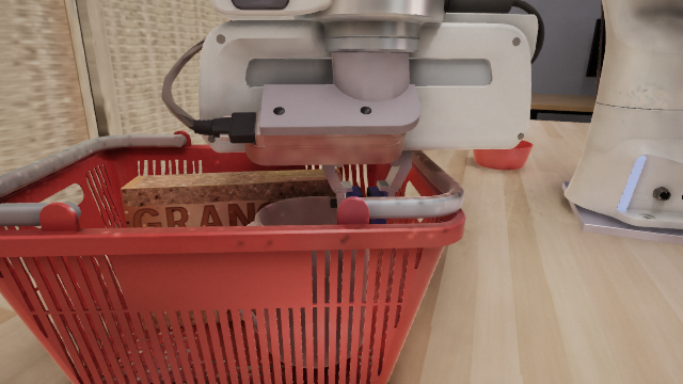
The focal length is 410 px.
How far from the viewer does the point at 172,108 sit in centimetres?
22.7

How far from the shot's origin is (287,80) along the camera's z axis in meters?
0.238

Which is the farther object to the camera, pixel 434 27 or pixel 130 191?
pixel 130 191

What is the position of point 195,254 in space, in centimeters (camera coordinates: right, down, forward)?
(-7.6, 3.3, 21.6)

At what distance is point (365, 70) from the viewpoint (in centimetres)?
22.1

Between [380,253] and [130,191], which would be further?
[380,253]

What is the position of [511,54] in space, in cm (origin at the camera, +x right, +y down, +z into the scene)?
(9.9, -7.9, 24.0)

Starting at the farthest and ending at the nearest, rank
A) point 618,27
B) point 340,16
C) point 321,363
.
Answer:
1. point 618,27
2. point 321,363
3. point 340,16

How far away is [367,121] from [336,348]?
15.3cm

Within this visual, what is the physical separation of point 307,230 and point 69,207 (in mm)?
114

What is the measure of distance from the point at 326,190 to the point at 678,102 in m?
0.471

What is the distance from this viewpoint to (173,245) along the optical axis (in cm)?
20.0

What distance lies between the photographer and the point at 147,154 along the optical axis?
0.377 metres

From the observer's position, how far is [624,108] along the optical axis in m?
0.529

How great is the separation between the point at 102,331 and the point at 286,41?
19.6 centimetres

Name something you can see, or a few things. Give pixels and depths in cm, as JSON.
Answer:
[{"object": "red basket", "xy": [168, 266], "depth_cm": 21.9}]

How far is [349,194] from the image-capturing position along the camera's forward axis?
0.882 ft

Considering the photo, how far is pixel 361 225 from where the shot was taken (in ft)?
0.687
